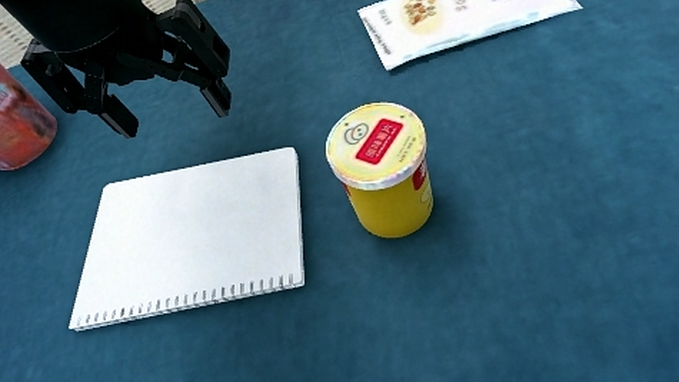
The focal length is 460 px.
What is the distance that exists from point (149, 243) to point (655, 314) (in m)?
0.404

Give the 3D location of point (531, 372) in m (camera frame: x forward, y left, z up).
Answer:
(0.302, -0.125, -0.118)

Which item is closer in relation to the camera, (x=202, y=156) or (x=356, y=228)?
(x=356, y=228)

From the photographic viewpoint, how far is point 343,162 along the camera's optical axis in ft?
1.055

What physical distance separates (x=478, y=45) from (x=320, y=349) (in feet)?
1.089

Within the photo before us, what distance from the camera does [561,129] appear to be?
392 mm

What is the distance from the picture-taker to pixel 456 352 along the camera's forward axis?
320mm

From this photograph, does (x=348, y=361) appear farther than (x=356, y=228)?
No

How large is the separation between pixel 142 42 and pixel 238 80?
203mm

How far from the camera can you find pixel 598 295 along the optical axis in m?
0.316

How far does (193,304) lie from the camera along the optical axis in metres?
0.385

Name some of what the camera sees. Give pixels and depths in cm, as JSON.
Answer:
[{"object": "yellow round container", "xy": [395, 216], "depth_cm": 34.9}, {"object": "white spiral notebook", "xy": [226, 203], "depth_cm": 43.2}, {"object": "red canister", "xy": [7, 108], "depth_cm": 50.8}, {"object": "white snack bag", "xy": [448, 10], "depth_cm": 48.7}]

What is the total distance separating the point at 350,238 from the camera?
389 millimetres

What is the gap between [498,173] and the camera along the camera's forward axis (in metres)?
0.385

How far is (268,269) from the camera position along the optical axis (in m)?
0.383

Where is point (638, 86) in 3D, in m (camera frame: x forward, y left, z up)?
(0.395, -0.257, 0.090)

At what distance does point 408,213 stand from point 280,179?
0.445 ft

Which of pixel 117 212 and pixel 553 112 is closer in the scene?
pixel 553 112
